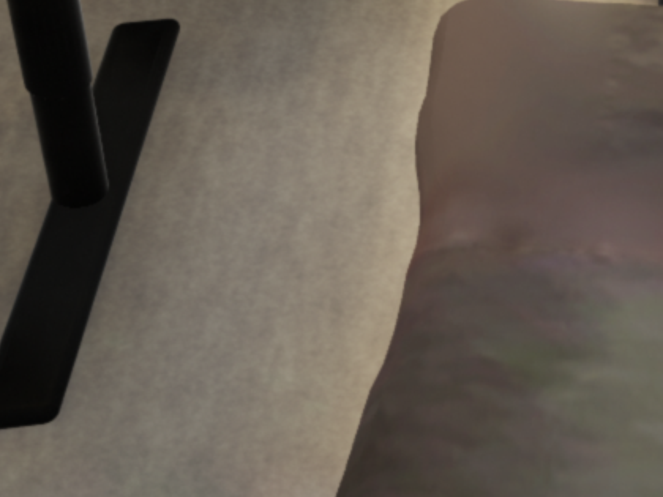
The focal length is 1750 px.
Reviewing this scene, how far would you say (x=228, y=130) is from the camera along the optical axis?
2.178m

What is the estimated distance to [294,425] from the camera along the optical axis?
1.851 metres

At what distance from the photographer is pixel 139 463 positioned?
1.830 metres

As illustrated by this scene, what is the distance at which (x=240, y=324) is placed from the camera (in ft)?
6.410

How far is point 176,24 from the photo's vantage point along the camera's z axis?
2.288 metres

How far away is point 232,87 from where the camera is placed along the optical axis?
2.233m

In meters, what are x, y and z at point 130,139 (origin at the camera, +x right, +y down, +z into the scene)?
(-0.243, -0.132, 2.131)

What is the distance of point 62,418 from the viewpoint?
1876 millimetres

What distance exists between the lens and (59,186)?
6.675 feet

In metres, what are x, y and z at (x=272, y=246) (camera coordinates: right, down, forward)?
(-0.068, -0.002, 2.033)

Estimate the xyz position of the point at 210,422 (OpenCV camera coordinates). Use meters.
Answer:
(-0.126, 0.182, 1.861)

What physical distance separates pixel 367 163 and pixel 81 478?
0.541m

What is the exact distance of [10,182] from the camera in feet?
7.000
